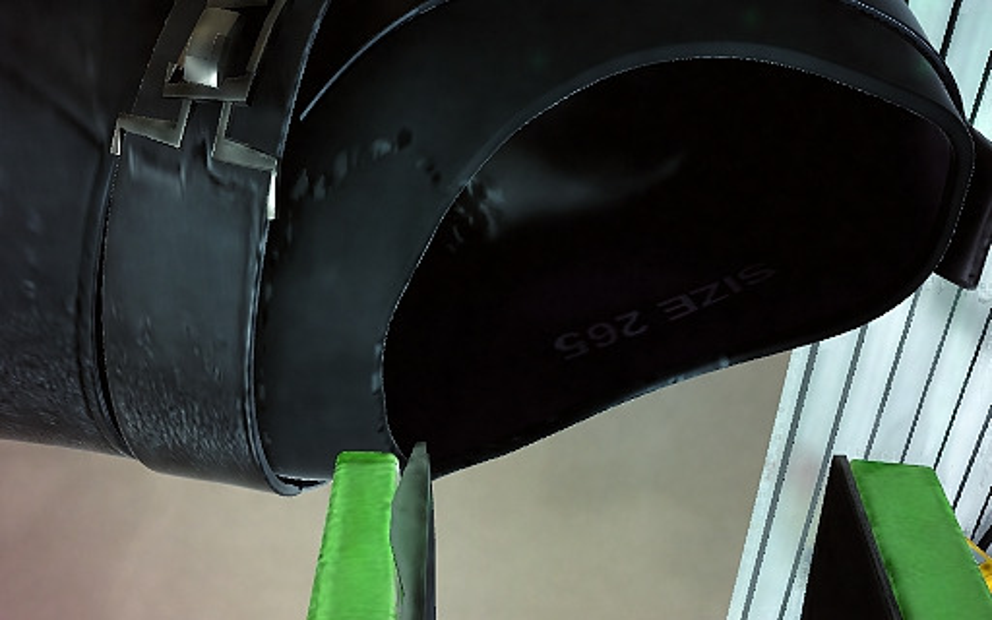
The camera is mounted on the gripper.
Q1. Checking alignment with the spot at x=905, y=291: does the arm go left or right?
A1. Right

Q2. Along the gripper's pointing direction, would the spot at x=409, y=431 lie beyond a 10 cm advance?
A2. No

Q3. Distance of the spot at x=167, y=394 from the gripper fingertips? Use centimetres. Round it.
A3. 7 cm

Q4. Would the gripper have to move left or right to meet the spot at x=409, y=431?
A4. Left

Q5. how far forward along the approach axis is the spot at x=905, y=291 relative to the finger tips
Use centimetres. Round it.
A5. 8 cm

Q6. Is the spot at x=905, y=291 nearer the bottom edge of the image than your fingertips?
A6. No

